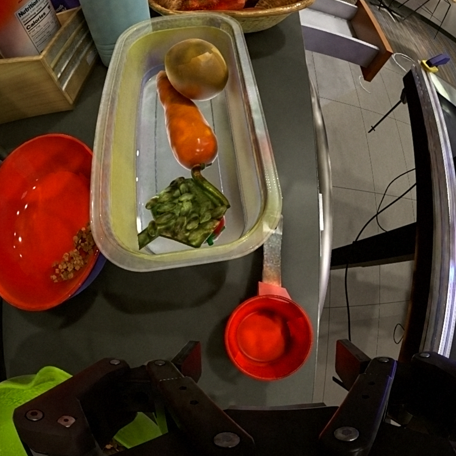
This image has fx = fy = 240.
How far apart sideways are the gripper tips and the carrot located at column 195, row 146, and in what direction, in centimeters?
left: 5.5

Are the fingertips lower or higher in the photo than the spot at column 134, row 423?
higher

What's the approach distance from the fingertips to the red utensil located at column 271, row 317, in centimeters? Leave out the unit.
5.9

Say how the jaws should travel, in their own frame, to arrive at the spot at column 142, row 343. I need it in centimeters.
left: 10.4, down: 1.6, forward: 4.3

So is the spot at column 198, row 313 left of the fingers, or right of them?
left

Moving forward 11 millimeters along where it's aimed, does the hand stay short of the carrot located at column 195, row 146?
yep

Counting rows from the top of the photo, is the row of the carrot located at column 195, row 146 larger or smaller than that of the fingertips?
smaller

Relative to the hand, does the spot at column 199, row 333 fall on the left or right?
left

